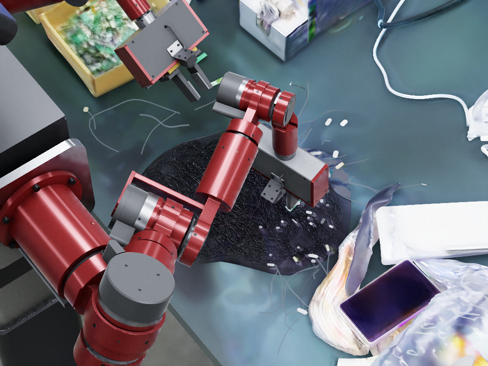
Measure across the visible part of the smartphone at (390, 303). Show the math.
Physical size ≈ 9.7 cm
Endpoints: (374, 279), (404, 324)
Size in pixels = √((404 − 374)² + (324 − 279)²) = 54 px
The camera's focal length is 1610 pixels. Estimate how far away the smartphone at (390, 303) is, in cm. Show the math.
Distance = focal length × physical size / size in pixels = 1610 × 9.7 / 54 = 289.2 cm
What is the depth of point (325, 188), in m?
2.740
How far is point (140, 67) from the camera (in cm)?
275.6
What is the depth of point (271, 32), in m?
3.048
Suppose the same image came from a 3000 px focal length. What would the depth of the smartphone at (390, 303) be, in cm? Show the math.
Distance = focal length × physical size / size in pixels = 3000 × 9.7 / 54 = 538.9 cm
